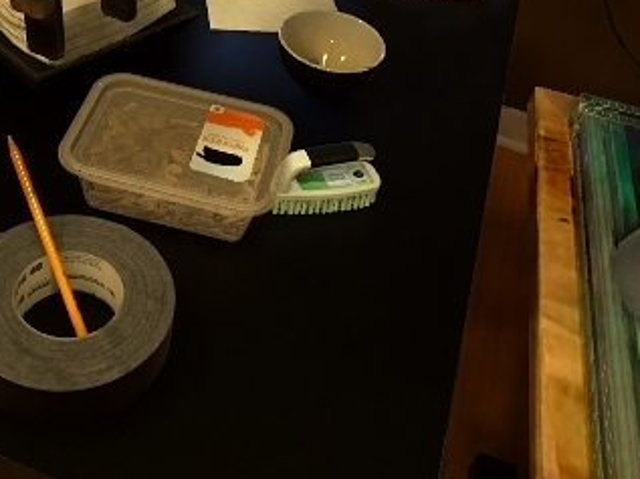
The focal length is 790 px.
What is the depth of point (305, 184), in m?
0.722
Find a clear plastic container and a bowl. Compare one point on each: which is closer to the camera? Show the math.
Clear plastic container: at (122, 112), depth ≈ 70.9 cm
Bowl: at (328, 35), depth ≈ 89.7 cm
Comparison: 70.9 < 89.7
Closer to the camera: clear plastic container
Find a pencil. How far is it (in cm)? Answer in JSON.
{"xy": [19, 162], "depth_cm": 60.7}
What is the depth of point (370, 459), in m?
0.563
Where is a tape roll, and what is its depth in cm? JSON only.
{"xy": [91, 247], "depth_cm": 61.1}
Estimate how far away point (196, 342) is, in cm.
61.7
